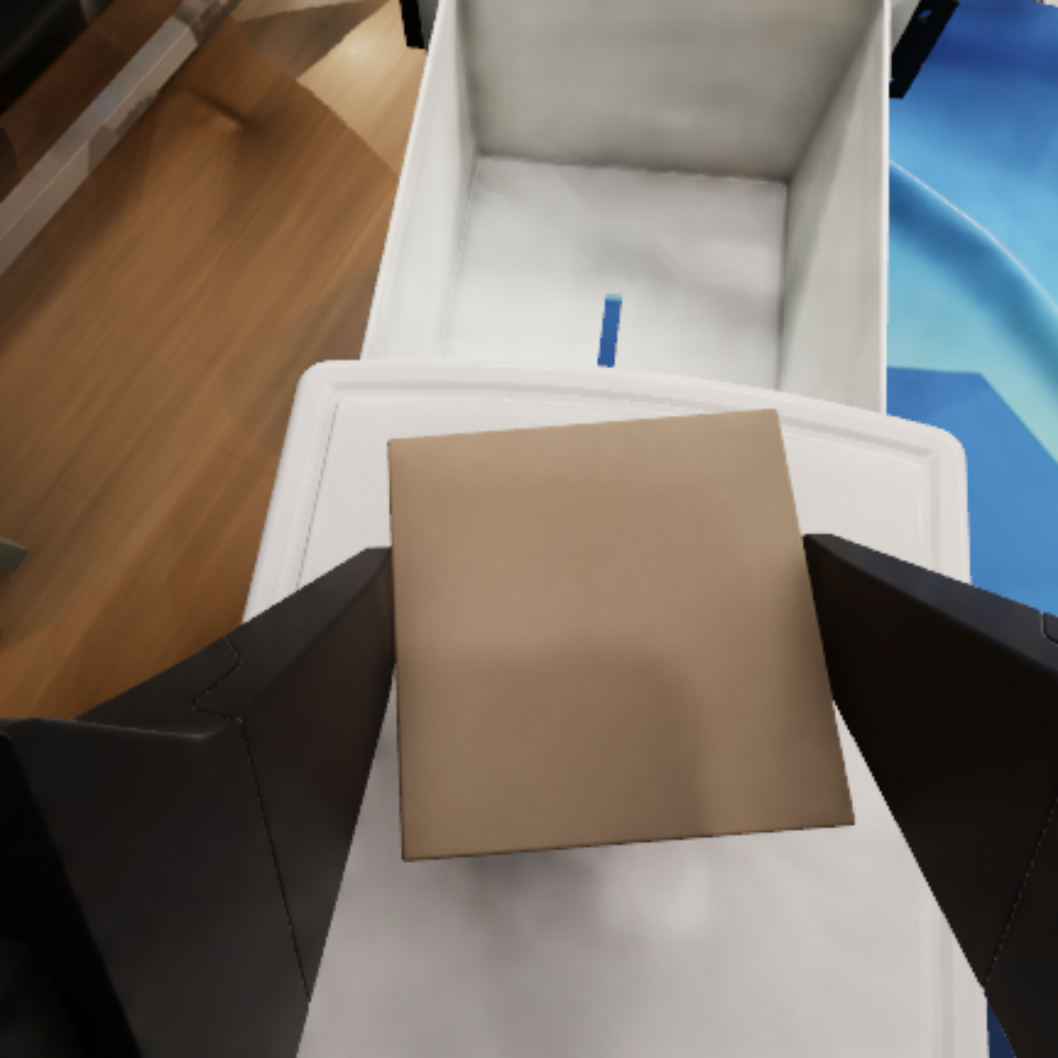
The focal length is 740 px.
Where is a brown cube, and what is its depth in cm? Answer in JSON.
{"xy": [608, 694], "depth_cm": 10.0}
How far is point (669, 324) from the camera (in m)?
0.301
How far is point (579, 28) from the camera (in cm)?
26.5
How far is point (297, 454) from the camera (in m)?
0.187
